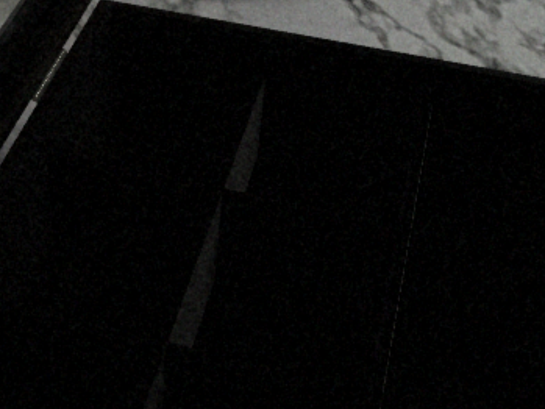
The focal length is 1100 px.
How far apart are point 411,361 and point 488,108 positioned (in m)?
0.121

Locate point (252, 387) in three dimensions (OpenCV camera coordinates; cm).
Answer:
(-0.7, 6.5, 39.4)

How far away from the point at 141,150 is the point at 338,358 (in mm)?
153

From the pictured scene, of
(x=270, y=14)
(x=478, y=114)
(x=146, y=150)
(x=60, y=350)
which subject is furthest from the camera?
(x=270, y=14)

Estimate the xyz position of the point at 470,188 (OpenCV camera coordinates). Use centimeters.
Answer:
(9.4, -0.8, 53.5)

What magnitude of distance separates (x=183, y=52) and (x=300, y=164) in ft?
0.271

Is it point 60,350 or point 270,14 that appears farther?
point 270,14

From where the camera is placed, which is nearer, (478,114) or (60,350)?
(60,350)

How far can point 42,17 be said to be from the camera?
0.488 m

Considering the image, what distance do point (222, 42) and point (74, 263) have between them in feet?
0.401

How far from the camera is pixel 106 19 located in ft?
1.654

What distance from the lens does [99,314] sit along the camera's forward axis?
18.37 inches

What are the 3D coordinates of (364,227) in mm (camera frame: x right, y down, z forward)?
(37, 9, 447)

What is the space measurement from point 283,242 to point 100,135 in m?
0.126

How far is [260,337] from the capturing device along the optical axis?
466mm

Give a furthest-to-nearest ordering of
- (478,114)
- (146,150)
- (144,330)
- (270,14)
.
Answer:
1. (270,14)
2. (146,150)
3. (478,114)
4. (144,330)

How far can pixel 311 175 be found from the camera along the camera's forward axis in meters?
0.542

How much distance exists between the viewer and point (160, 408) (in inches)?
16.04

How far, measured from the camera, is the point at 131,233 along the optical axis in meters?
0.478

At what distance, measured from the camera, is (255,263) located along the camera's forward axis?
47.4cm

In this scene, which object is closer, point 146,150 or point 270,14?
point 146,150

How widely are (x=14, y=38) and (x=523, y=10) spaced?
33.8 cm

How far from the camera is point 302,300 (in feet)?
1.585
